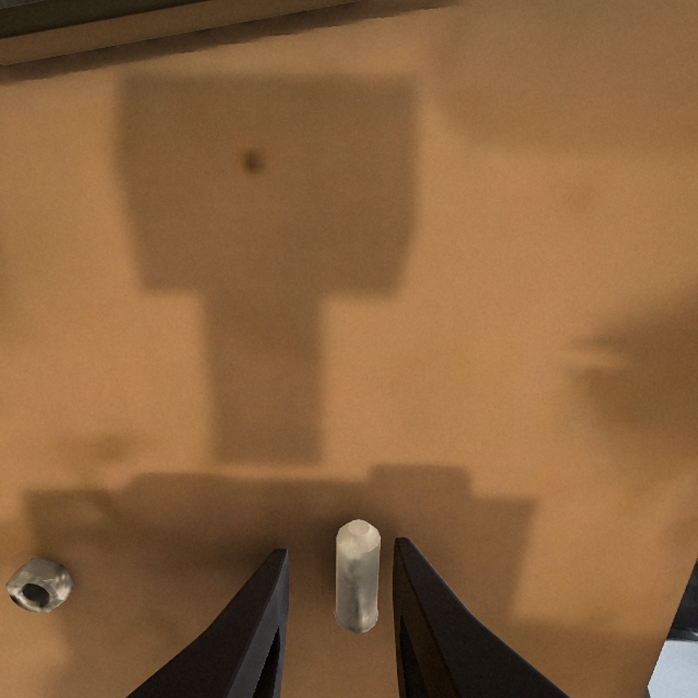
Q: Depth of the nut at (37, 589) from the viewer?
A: approximately 0.116 meters
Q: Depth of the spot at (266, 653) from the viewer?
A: approximately 0.081 meters
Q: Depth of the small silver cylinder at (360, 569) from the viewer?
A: approximately 0.102 meters
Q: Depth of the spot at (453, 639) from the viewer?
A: approximately 0.065 meters
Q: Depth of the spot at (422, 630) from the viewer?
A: approximately 0.072 meters
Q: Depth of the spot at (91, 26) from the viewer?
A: approximately 0.061 meters
